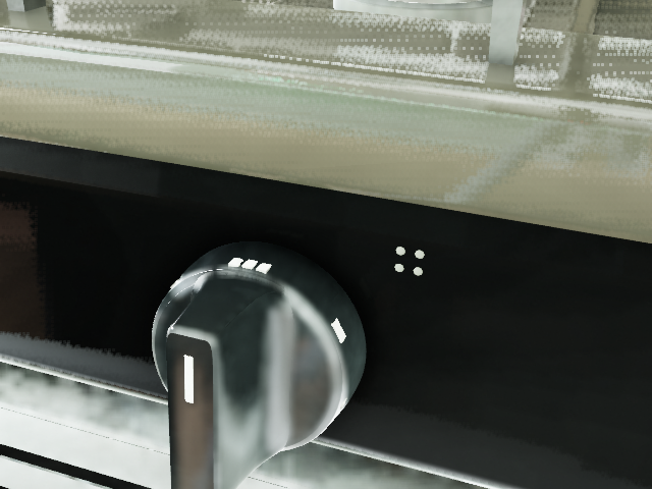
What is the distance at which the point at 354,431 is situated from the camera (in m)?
0.20

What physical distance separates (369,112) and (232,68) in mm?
30

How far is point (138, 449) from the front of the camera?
9.01 inches

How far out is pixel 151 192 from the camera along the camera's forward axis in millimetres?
192

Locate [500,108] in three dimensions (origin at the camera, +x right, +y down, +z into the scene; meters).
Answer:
(0.032, -0.025, 0.143)

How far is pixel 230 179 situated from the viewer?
0.18 metres

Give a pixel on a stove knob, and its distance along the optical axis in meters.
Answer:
[254, 382], 0.173 meters

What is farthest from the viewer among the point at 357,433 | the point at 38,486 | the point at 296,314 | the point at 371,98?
the point at 38,486

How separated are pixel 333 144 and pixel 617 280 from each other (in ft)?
0.22

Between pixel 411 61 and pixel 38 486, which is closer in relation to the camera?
pixel 411 61

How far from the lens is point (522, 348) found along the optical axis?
175 mm

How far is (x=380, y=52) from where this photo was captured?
0.16 meters

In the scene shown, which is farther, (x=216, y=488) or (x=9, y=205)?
(x=9, y=205)

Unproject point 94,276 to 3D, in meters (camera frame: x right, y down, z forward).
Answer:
(-0.063, 0.009, 0.209)

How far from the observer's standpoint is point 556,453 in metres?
0.18

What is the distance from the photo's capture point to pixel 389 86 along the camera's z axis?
0.15 metres

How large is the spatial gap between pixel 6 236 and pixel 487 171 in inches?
5.39

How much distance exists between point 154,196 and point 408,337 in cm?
7.2
